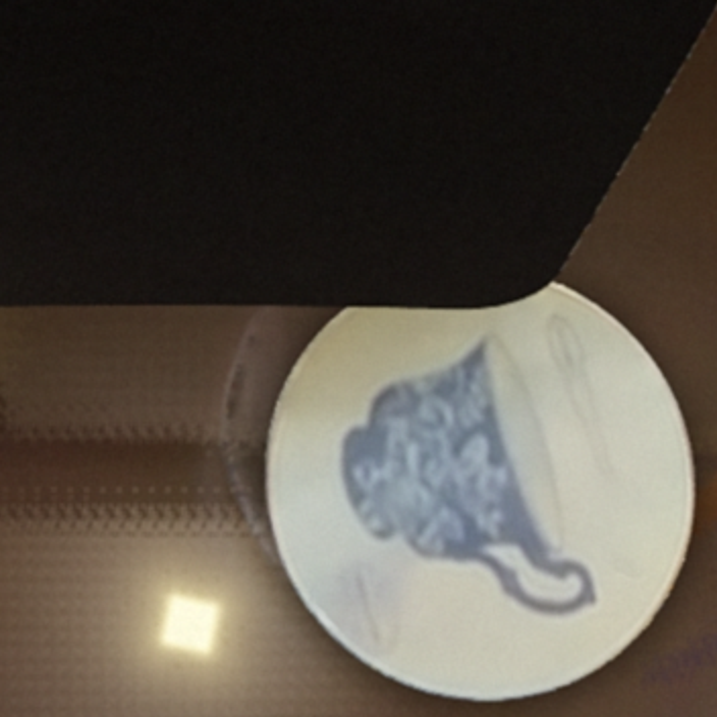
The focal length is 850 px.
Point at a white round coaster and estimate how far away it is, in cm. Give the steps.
Position in the image: (461, 432)
Edges: (269, 522), (694, 471)
Size in the image = sqrt((694 - 269)**2 + (522 - 471)**2) = 428 px
True size ~ 9.9 cm
Distance = focal length * true size / size in the image = 850 * 9.9 / 428 = 19.7 cm
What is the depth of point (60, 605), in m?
0.17
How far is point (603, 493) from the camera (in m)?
0.19
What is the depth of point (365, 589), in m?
0.18
